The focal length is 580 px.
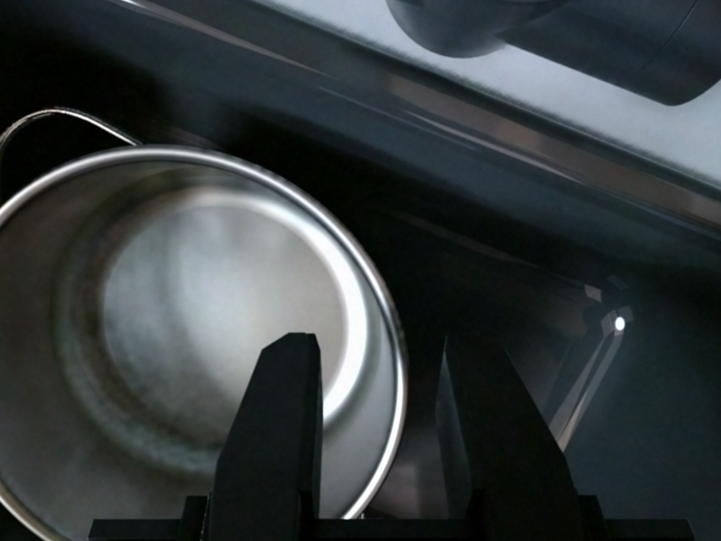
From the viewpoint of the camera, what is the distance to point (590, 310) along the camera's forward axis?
194 millimetres

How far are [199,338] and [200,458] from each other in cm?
4.4

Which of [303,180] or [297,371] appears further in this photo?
[303,180]

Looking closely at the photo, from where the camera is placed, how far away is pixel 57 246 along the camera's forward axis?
0.175 metres

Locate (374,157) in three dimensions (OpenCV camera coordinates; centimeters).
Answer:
(0.4, -3.2, 16.5)

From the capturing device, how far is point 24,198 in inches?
5.39

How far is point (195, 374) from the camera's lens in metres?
0.200

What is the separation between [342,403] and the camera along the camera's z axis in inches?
7.84

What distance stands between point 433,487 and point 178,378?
99 mm

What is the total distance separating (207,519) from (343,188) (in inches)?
4.69

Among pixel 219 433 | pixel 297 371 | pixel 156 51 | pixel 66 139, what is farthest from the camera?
pixel 219 433

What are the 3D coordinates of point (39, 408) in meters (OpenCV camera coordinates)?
(-0.099, 0.042, 0.176)

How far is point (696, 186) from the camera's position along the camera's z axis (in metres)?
0.123

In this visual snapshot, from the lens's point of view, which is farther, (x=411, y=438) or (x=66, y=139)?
(x=411, y=438)

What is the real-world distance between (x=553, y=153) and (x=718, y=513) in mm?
105

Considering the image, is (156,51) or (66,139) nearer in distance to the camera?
(156,51)

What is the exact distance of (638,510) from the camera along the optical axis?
0.171 metres

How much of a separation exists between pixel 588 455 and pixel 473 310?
6.2cm

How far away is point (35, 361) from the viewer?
179mm

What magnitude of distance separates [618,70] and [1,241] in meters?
0.142

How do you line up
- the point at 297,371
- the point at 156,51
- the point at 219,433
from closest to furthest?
the point at 297,371
the point at 156,51
the point at 219,433

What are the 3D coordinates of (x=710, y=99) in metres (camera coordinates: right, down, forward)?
(0.074, -0.036, 0.124)

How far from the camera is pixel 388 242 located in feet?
0.627
